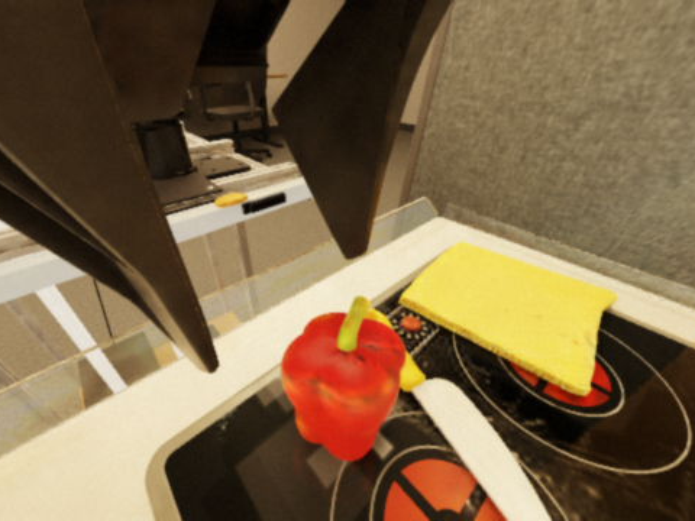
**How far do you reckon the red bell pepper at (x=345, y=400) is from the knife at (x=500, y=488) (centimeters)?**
7.9

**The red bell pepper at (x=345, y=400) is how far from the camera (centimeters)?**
9.3

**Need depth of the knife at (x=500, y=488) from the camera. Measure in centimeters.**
11.8

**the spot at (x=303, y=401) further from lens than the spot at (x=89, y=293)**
No

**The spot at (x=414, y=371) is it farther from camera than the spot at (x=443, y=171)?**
No

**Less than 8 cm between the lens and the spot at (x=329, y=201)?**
No

